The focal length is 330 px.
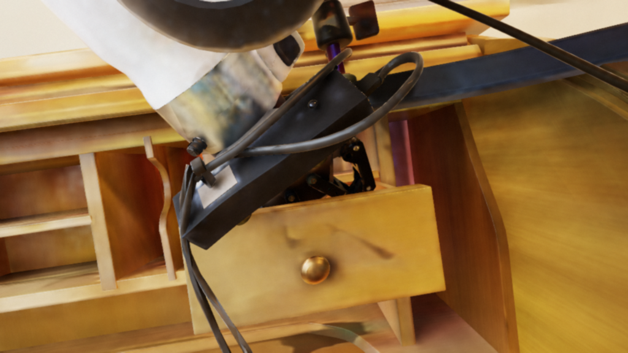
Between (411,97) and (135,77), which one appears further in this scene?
(411,97)

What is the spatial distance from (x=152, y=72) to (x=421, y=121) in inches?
16.25

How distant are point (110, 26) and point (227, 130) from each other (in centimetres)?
8.7

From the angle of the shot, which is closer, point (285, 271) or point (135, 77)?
point (135, 77)

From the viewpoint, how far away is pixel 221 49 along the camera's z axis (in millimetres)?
138

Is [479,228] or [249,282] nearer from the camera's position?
[249,282]

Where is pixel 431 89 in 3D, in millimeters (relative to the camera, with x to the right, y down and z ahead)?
(86, -64, 238)

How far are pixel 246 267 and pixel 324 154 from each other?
11.8 centimetres

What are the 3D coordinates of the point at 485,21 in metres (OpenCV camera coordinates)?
(0.096, -0.087, 0.183)

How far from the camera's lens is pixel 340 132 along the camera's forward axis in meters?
0.163

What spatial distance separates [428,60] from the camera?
0.353 metres

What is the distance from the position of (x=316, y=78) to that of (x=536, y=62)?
0.156 m

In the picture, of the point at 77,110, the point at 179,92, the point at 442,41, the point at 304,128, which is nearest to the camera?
the point at 304,128

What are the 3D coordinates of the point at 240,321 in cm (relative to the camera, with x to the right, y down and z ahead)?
(-5.7, 11.2, 25.2)

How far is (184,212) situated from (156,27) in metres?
0.099

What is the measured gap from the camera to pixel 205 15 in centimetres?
11.1

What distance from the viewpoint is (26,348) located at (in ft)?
1.840

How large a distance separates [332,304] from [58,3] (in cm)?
26.2

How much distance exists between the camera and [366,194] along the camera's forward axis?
26.5 cm

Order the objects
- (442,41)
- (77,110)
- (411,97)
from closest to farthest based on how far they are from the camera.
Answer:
1. (411,97)
2. (77,110)
3. (442,41)

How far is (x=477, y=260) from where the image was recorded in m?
0.404

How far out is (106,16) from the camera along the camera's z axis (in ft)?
0.589

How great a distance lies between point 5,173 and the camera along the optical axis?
508 millimetres
